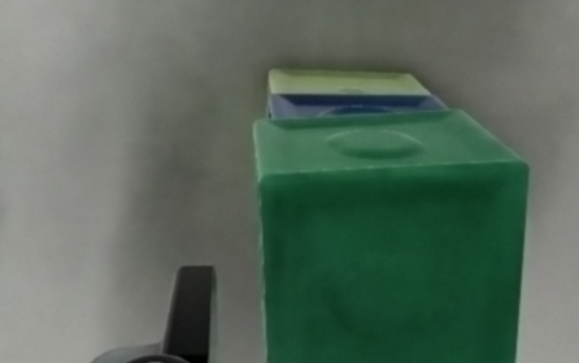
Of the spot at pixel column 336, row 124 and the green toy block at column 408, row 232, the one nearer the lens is the green toy block at column 408, row 232.
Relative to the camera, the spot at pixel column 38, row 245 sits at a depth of 33.9 cm.
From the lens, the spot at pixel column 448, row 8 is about 32.2 cm away.
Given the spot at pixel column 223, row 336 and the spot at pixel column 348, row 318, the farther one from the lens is the spot at pixel column 223, row 336.
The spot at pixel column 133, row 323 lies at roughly 35.2 cm from the camera.
